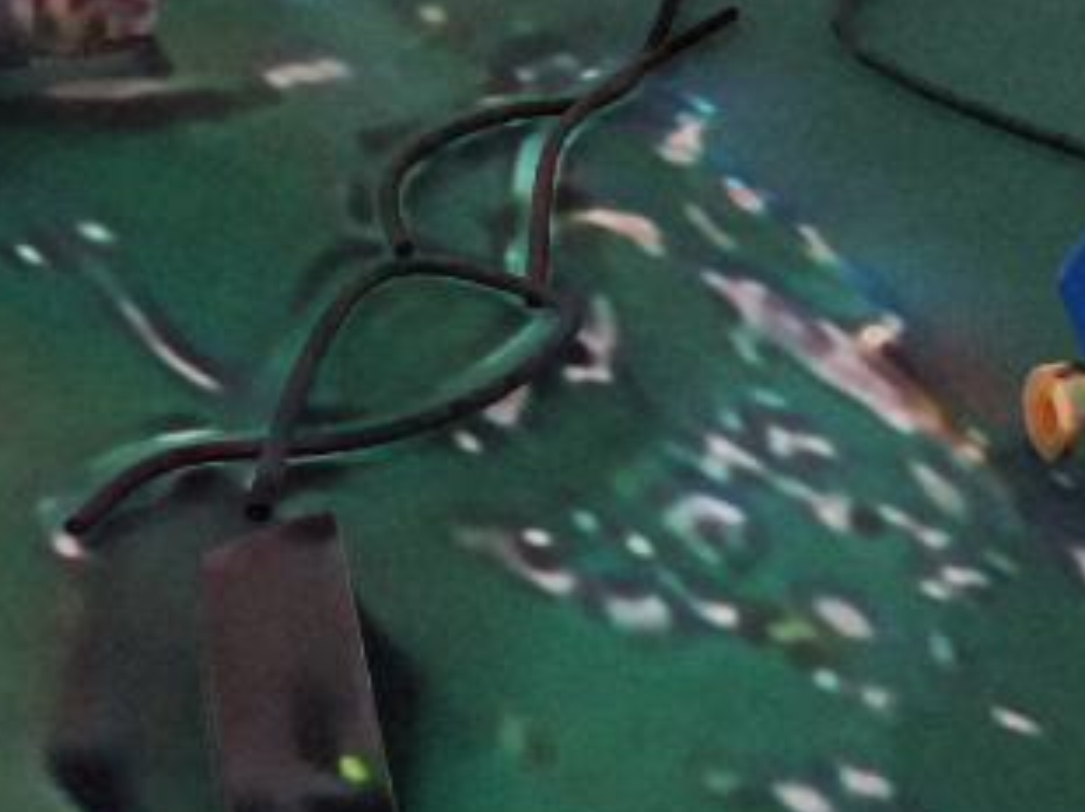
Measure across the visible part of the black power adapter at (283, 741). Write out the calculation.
True size ≈ 4.0 cm
Endpoints: (210, 751), (381, 729)
Size in pixels = √((381 − 210)² + (751 − 729)²) = 172 px
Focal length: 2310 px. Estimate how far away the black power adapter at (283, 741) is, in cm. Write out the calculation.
Distance from the camera = focal length × true size / size in pixels = 2310 × 4.0 / 172 = 53.7 cm
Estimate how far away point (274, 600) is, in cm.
58.2
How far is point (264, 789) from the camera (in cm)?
51.1
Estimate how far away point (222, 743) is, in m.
0.530
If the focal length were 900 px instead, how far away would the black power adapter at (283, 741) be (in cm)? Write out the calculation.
Distance from the camera = focal length × true size / size in pixels = 900 × 4.0 / 172 = 20.9 cm
